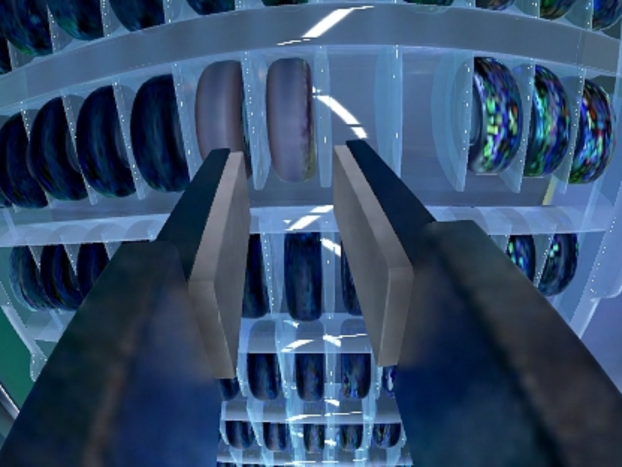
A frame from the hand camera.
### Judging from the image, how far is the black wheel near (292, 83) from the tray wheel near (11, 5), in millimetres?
100

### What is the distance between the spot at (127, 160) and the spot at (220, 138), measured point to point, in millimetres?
47

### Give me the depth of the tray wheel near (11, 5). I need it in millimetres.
81

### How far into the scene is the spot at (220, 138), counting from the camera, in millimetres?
109

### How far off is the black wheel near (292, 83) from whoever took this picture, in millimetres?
107

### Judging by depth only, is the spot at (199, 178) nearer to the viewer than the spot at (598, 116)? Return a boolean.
True

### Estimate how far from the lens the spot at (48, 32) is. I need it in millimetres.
99

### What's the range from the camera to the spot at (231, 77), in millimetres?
109

